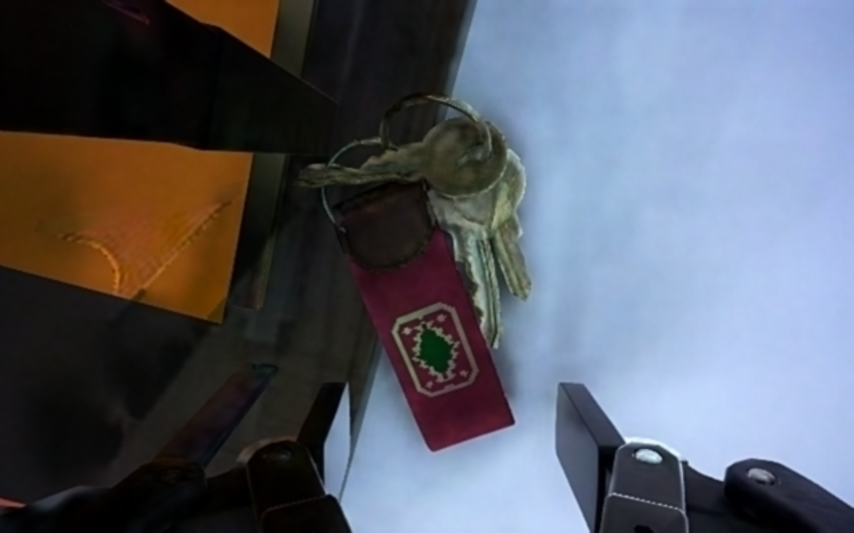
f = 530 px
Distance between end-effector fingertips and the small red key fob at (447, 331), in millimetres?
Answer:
22 millimetres.
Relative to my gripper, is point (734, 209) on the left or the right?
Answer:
Right.
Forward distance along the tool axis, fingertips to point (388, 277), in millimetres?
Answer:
7 millimetres.
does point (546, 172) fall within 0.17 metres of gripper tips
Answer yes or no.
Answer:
Yes.
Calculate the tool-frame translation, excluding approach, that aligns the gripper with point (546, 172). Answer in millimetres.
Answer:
You'd move 28 millimetres to the right and 67 millimetres up.
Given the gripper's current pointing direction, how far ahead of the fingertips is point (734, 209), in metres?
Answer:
0.016 metres.
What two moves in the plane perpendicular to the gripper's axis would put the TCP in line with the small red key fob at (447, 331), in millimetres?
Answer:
Left 1 millimetre, up 21 millimetres.
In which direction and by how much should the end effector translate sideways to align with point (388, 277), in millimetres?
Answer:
Left 18 millimetres.
